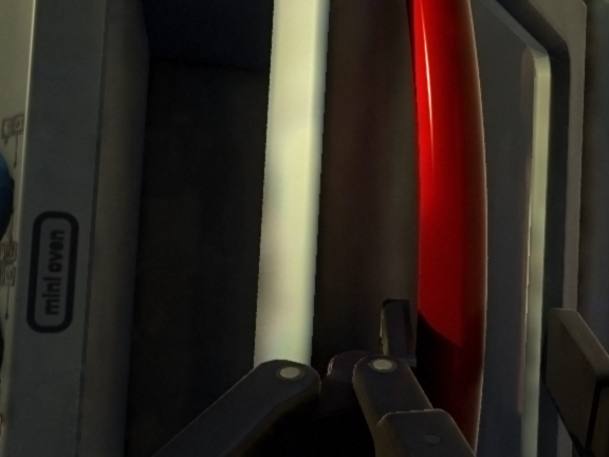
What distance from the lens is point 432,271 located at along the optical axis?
15.5 cm

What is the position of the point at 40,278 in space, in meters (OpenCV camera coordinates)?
(-0.108, 0.021, 0.255)

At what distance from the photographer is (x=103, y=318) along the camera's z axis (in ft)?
1.02

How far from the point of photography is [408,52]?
187mm

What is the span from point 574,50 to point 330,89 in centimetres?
23.3

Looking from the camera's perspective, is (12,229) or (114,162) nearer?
(12,229)

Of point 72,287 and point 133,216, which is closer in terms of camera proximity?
point 72,287

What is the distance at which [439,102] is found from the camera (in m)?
0.16

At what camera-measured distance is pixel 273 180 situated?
162 mm

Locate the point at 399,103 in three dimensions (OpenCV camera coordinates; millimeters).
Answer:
(29, -38, 183)

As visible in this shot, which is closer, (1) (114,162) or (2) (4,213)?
(2) (4,213)

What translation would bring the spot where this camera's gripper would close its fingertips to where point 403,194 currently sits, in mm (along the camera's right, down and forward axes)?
(-16, -39, 18)

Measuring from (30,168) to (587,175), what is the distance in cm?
30.2

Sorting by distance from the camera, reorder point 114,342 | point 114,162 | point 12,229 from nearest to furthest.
point 12,229, point 114,162, point 114,342

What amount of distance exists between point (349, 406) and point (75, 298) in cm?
17.5

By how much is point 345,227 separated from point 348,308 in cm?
2.2

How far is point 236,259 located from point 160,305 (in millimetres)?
75

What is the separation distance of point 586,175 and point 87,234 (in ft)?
0.93

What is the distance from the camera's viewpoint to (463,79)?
0.523ft

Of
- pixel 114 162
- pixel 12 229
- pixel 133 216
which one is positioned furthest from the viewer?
pixel 133 216

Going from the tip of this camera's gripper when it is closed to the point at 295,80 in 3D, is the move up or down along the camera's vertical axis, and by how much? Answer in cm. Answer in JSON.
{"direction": "up", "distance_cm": 6.7}

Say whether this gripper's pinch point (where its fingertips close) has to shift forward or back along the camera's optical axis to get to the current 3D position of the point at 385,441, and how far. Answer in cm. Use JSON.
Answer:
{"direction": "back", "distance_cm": 6.9}

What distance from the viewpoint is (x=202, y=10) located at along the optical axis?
0.42m

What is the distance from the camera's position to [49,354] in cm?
25.5

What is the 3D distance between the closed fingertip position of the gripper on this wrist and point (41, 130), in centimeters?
19.1

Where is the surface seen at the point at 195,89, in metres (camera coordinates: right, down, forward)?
(-0.096, -0.122, 0.540)

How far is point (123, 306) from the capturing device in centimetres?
42.6
